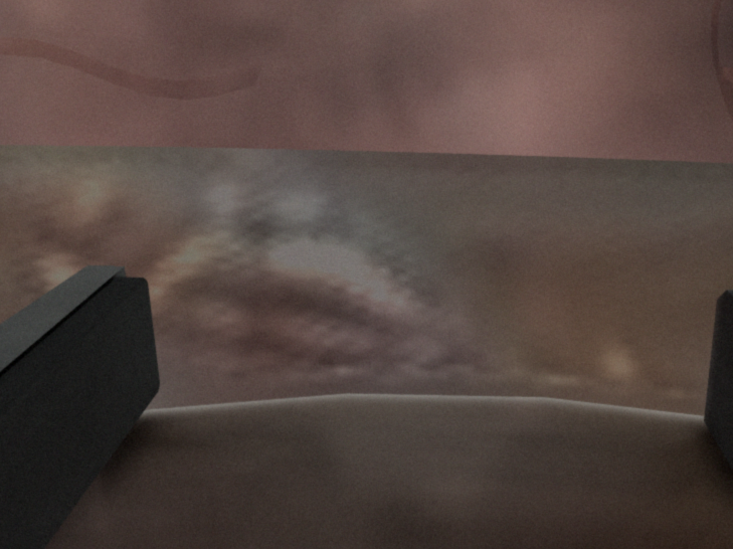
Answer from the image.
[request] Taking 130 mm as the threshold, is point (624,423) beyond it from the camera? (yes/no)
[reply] no
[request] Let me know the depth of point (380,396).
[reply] 85 mm
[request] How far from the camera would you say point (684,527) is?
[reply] 70 mm
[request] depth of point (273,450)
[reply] 77 mm
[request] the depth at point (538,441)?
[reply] 75 mm
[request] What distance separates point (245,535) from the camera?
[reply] 73 mm
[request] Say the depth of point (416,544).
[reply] 71 mm
